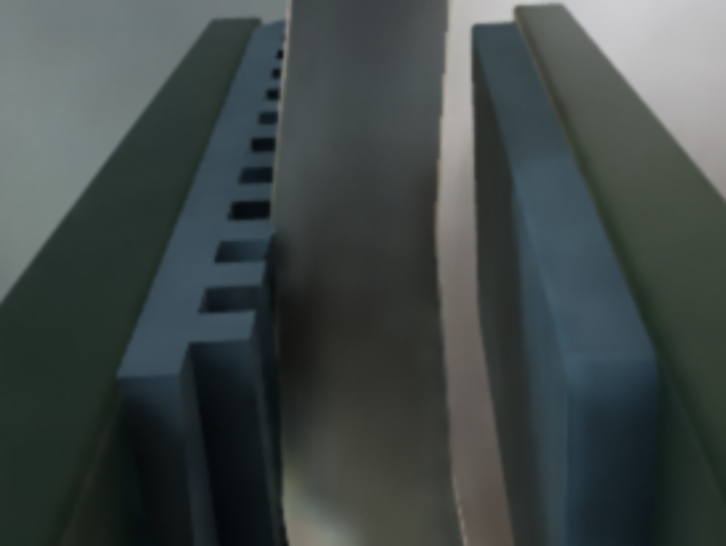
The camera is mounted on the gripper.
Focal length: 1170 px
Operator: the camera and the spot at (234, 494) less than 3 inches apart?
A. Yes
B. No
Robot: A. Yes
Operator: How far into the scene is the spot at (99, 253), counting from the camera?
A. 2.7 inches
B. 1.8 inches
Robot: B. 1.8 inches
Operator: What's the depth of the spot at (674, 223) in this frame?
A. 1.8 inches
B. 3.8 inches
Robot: A. 1.8 inches
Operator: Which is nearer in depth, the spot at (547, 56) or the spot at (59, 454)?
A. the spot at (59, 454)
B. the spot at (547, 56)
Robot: A. the spot at (59, 454)
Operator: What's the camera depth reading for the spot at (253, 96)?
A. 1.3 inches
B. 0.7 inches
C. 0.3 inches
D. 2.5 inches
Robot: D. 2.5 inches
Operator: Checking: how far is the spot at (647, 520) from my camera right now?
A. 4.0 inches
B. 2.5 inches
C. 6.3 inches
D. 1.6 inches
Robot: D. 1.6 inches
